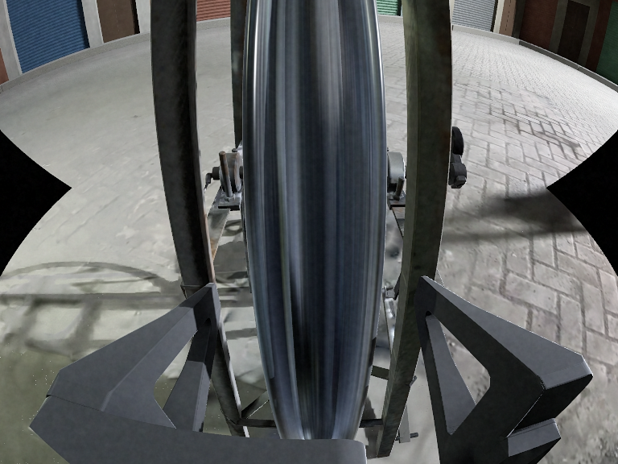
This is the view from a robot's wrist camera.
what is distance of the spot at pixel (501, 367) to the camera
Write numbers in words. -> Sixty-four millimetres
Please estimate how far the spot at pixel (501, 367) lies from the pedal-powered wheeled machine at (301, 58). Write numbers in words. -> One hundred three millimetres
how far the spot at pixel (366, 16) from the spot at pixel (187, 421)
Write numbers in words. -> One hundred forty-five millimetres
i need the depth for the spot at pixel (130, 365)
Write numbers in words. -> Sixty-two millimetres
What depth does the camera see the pedal-powered wheeled machine at (301, 58) at? Write numbers in words. -> Eighty-eight millimetres
Tell me the distance between the camera and the spot at pixel (342, 208). Write numbers in words. -> Ninety-six millimetres
